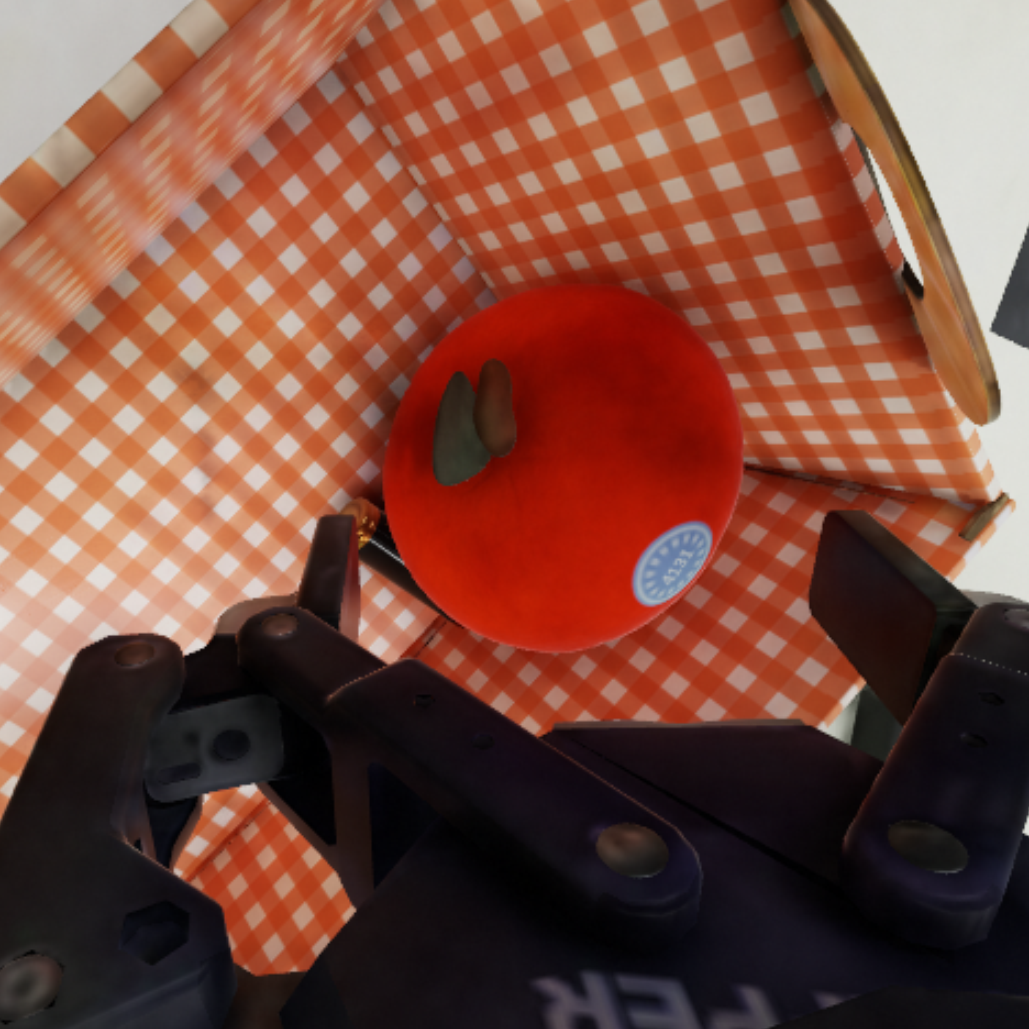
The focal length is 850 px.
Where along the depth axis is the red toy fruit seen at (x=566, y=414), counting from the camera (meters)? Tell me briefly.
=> The camera sees the red toy fruit seen at (x=566, y=414) at a depth of 0.170 meters.
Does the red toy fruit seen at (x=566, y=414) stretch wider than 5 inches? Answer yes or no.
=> no
